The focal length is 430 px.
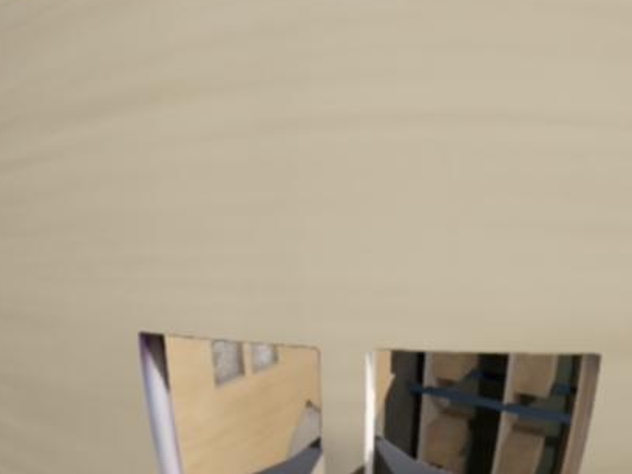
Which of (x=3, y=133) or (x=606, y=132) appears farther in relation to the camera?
(x=3, y=133)

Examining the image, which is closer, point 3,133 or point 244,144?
point 244,144

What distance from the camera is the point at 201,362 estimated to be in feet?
1.85

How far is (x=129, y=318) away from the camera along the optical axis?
12.6cm

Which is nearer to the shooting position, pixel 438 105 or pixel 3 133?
pixel 438 105

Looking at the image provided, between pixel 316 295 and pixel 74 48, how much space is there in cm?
12.6

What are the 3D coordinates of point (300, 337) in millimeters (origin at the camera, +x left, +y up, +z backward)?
(4, -26, -110)

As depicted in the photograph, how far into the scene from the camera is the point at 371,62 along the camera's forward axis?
4.08 inches

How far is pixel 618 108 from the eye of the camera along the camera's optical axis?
3.41 inches

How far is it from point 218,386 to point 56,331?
1.618 ft

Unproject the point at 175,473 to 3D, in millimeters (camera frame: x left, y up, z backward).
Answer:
(54, -85, -135)

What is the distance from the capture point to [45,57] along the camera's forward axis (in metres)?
0.14

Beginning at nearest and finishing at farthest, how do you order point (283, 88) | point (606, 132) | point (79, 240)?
point (606, 132) → point (283, 88) → point (79, 240)

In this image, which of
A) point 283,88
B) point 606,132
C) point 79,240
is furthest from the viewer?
point 79,240

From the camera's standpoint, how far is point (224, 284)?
0.12m

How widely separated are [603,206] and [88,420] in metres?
0.18

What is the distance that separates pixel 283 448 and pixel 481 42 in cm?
74.6

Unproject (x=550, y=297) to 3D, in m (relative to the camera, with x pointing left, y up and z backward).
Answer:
(-0.057, -0.014, -0.093)

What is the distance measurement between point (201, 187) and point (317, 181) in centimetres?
3.4

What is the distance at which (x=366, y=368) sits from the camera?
0.11 metres

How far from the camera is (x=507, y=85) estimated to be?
0.10 metres

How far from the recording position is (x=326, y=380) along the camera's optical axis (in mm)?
109

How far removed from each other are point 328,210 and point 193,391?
1.721ft
